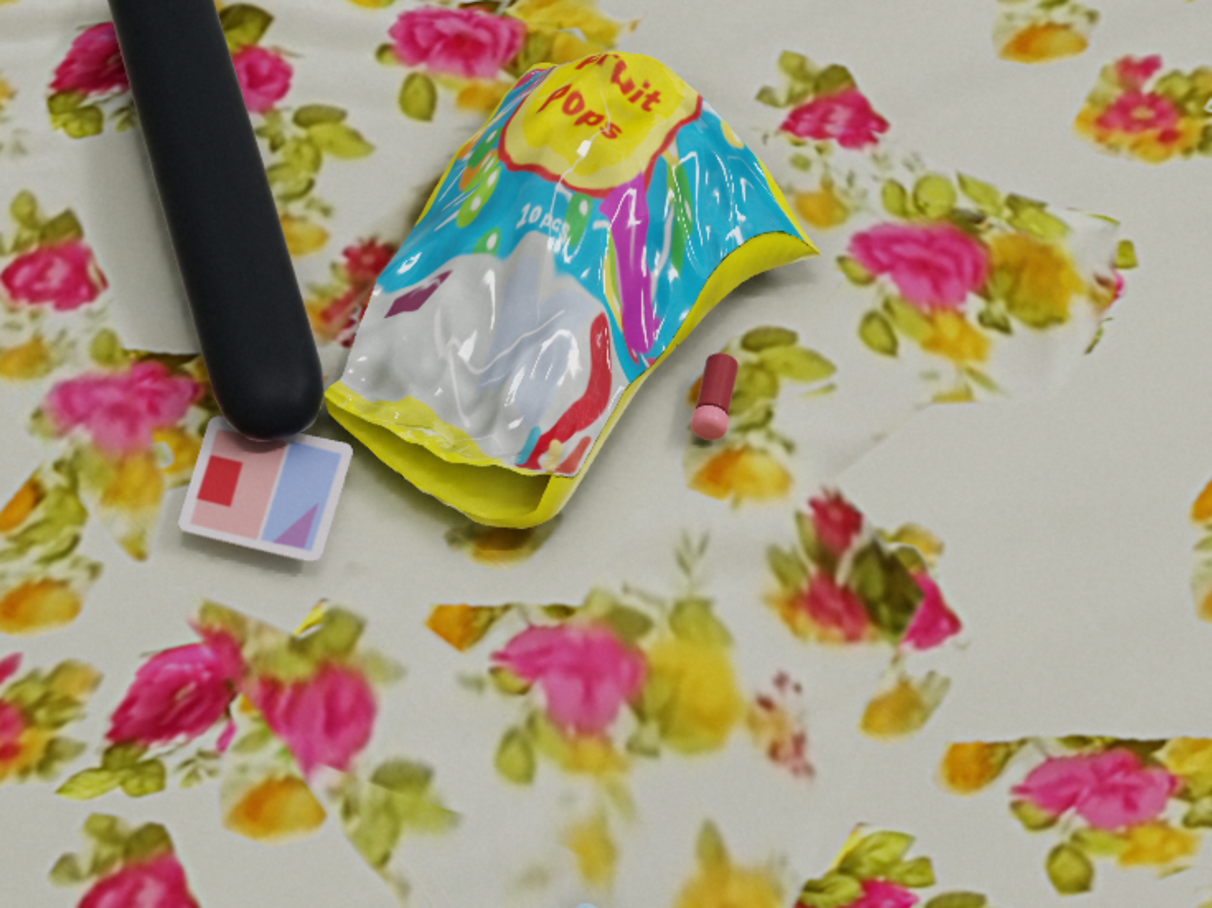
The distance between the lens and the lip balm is 5 feet.
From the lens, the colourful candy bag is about 5 feet away.
